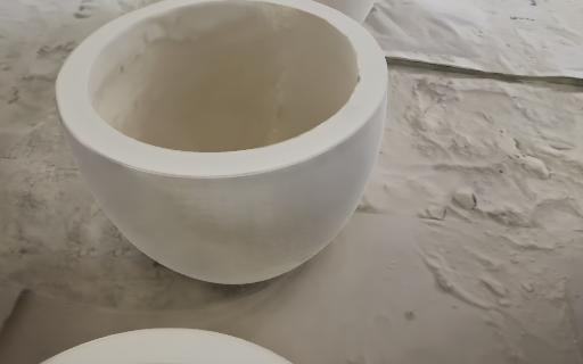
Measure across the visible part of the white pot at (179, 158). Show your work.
True size ≈ 19.1 cm
Opposite edges: (67, 142), (381, 142)
Size in the image = 381 - 67 = 314 px
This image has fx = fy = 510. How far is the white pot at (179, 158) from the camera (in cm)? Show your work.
Distance = focal length × true size / size in the image = 510 × 19.1 / 314 = 31.0 cm
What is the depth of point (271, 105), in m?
0.475
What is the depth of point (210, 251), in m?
0.320
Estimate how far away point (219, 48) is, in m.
0.449
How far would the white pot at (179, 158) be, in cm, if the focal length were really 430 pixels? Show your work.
Distance = focal length × true size / size in the image = 430 × 19.1 / 314 = 26.2 cm
